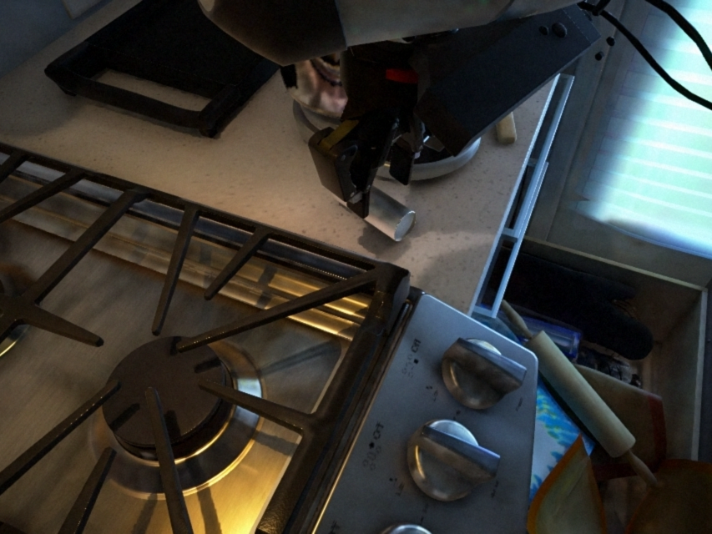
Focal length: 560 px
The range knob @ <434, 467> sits 35 centimeters from the camera.
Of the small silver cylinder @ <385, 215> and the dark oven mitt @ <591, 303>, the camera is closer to the small silver cylinder.
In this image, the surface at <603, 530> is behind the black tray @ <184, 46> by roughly 34 centimeters.
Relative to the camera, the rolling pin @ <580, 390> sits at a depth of 105 centimeters.
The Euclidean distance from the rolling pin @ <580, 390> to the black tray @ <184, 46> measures 89 centimeters.
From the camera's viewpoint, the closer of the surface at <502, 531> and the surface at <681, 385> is the surface at <502, 531>.
